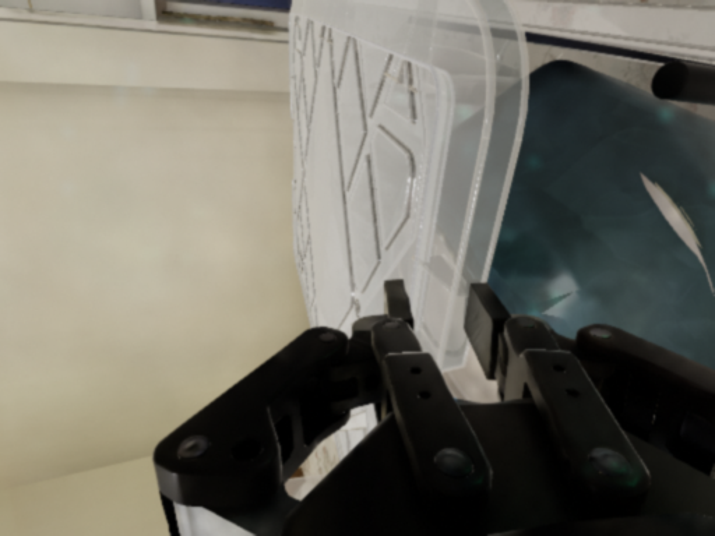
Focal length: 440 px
**Question:** which is nearer, the point at column 113, row 358 or the black cylinder at column 675, row 87
1) the point at column 113, row 358
2) the black cylinder at column 675, row 87
**Answer:** 2)

**Question:** How far is the point at column 76, row 374 from where the picture was taken?
1) 3.3 m
2) 0.7 m
3) 7.2 m
4) 1.6 m
**Answer:** 4)

**Question:** Compute the depth of the point at column 187, row 34 in camera coordinates.
1) 1.0 m
2) 0.6 m
**Answer:** 1)

**Question:** Quick one: depth of the point at column 249, row 288?
1) 2.8 m
2) 1.6 m
**Answer:** 2)

**Question:** How far would I have to move to get from the point at column 187, row 34 to the black cylinder at column 675, row 87 in a straight line?
1) 2.2 m
2) 1.0 m
3) 3.3 m
4) 1.5 m
**Answer:** 2)

**Question:** Estimate depth: the point at column 173, row 356.
1) 1.7 m
2) 1.2 m
**Answer:** 1)

